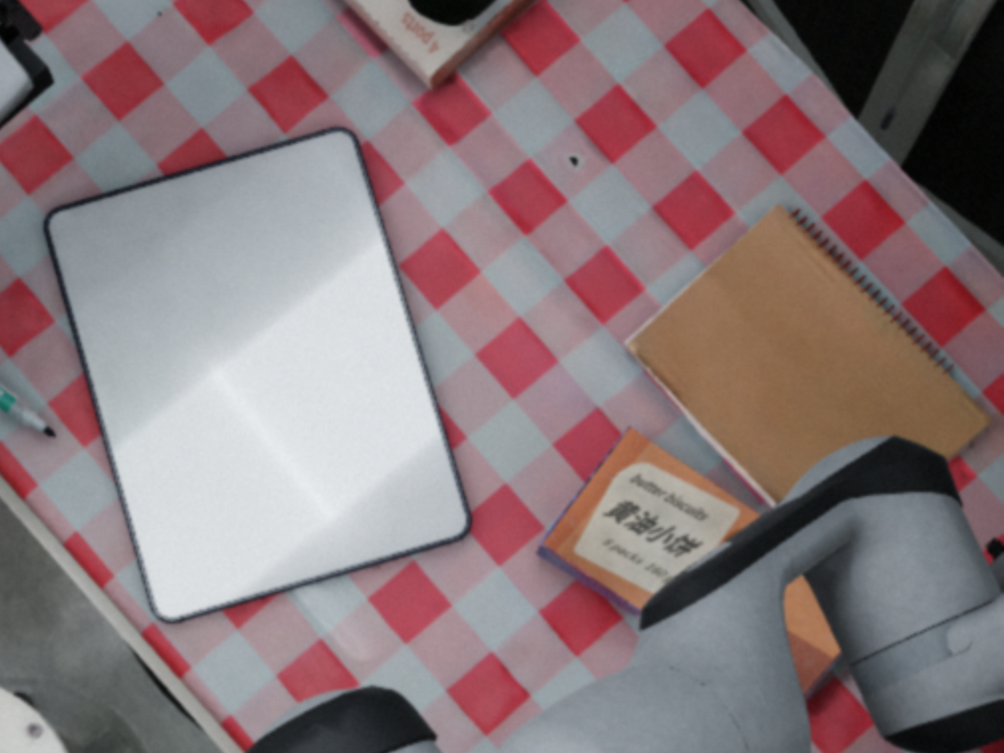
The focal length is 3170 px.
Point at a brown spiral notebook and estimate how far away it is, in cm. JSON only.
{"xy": [793, 313], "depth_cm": 217.5}
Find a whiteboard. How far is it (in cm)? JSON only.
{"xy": [345, 461], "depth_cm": 217.4}
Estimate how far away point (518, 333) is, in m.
2.189
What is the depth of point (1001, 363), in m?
2.177
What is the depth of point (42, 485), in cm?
218.2
